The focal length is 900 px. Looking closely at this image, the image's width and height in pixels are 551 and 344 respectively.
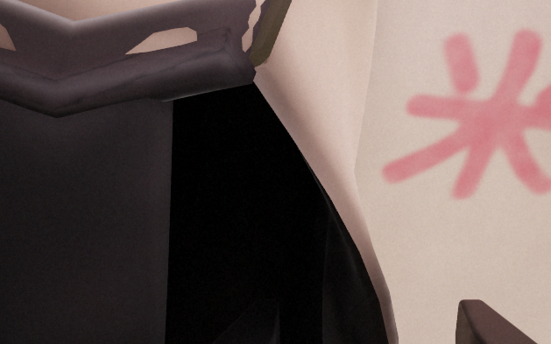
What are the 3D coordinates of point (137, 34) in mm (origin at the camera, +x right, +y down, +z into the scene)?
(-17, -17, 112)

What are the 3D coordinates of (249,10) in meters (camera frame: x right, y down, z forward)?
(-0.003, -0.020, 0.115)

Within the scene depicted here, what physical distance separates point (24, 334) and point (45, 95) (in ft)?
0.10

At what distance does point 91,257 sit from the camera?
0.367ft

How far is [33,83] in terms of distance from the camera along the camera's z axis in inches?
4.15

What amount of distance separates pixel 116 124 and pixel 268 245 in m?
0.15

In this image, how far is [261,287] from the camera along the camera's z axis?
27.1cm

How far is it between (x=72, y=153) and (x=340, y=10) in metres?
0.06

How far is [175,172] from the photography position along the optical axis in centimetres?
24.5

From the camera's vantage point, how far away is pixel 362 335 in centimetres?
14.2

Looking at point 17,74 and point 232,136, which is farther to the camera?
point 232,136

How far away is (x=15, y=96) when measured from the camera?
0.10 m

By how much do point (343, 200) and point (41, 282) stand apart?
3.9 cm

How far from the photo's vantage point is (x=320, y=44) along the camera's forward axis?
0.432ft

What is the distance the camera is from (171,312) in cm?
27.3

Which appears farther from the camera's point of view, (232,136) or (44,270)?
(232,136)

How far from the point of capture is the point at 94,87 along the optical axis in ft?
0.35

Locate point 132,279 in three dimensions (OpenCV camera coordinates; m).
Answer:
(-0.018, 0.013, 0.113)

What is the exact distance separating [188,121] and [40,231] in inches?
4.99
